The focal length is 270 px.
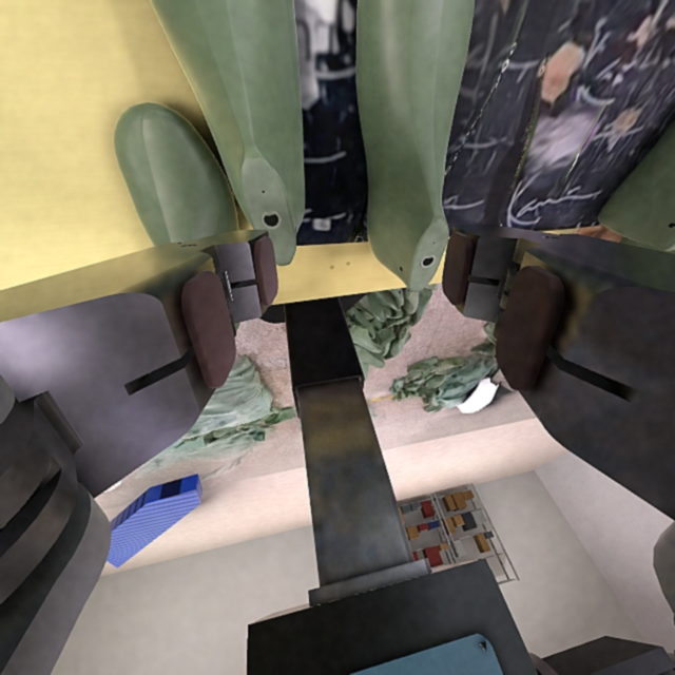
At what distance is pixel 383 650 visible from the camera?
0.276 metres

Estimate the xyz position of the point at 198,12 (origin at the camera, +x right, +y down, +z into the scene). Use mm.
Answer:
(-73, -171, 141)

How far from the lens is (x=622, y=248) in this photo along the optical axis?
68 millimetres

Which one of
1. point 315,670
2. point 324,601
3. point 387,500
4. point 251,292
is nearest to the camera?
point 251,292

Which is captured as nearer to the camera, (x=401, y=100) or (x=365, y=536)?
(x=401, y=100)

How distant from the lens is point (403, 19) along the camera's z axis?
0.171 meters

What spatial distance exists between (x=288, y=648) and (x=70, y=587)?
0.374 m

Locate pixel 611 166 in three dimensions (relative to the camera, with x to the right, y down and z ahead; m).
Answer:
(0.321, -0.201, 0.316)

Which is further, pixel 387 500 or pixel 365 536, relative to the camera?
pixel 387 500

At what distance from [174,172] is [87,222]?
0.123 metres

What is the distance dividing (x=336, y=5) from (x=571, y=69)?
0.215 m

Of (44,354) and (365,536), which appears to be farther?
(365,536)

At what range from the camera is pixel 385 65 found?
18.5cm

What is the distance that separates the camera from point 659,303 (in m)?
0.041

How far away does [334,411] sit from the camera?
1.559 feet

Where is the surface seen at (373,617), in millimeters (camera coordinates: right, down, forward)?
(39, 303, 292)

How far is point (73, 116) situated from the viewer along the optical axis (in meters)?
0.208

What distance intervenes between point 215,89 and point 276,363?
62.55 inches

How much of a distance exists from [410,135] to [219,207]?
0.173 metres

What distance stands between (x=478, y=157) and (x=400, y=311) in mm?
1237

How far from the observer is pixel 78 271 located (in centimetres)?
6.2

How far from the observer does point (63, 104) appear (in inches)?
8.00

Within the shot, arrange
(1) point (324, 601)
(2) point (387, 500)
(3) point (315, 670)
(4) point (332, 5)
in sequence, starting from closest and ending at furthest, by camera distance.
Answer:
(4) point (332, 5), (3) point (315, 670), (1) point (324, 601), (2) point (387, 500)
